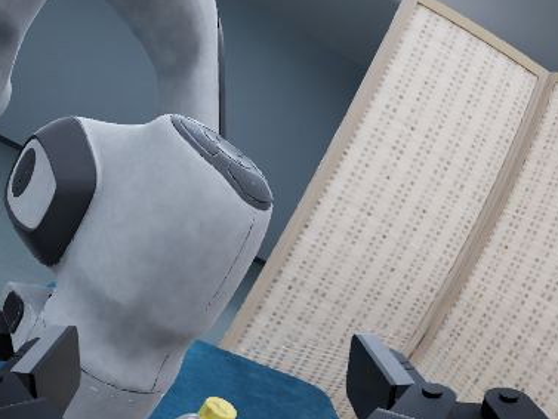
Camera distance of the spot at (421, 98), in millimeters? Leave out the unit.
1138

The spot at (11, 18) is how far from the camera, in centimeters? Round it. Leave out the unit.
46

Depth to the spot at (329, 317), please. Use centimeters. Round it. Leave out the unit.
118

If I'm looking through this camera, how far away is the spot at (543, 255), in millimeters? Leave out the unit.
963

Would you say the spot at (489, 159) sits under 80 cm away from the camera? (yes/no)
no

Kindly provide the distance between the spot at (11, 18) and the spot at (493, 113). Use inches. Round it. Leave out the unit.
44

